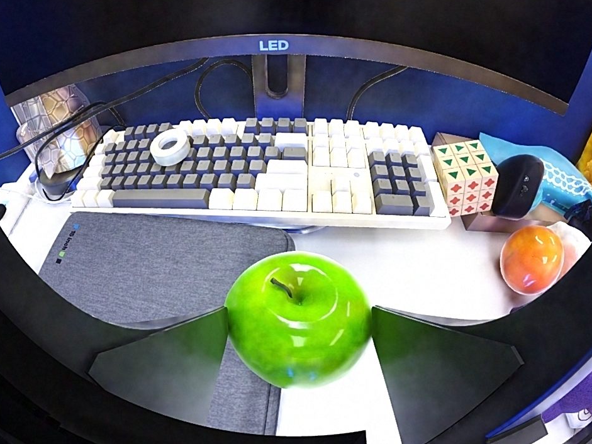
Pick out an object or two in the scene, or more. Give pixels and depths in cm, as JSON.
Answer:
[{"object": "small puzzle cube", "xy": [459, 164], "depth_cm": 24.4}, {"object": "green apple", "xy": [317, 324], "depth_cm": 10.6}, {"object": "white ring", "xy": [175, 139], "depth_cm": 28.2}, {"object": "orange-red round fruit", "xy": [543, 260], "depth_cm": 18.5}]

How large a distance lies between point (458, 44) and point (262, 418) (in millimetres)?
309

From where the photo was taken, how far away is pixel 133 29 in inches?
5.72

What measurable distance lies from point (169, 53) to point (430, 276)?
1.004ft

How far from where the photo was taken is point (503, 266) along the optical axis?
0.23 meters

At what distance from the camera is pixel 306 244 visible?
27.1 centimetres

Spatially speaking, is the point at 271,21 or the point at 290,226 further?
the point at 290,226

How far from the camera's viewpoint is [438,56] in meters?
0.16

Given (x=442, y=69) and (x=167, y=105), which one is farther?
(x=167, y=105)

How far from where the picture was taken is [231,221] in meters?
0.26

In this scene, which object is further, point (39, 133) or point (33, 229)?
point (33, 229)

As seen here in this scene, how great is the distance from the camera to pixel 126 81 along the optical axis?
321mm

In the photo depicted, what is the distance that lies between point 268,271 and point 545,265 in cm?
25.8

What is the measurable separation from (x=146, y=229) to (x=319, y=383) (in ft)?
0.70

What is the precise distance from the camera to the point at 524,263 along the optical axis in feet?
0.66

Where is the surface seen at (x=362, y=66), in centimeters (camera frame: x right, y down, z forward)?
(8.5, -20.0, 30.8)

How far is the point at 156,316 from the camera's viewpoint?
0.19m

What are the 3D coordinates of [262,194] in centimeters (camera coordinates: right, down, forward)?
(-3.2, -2.5, 25.3)
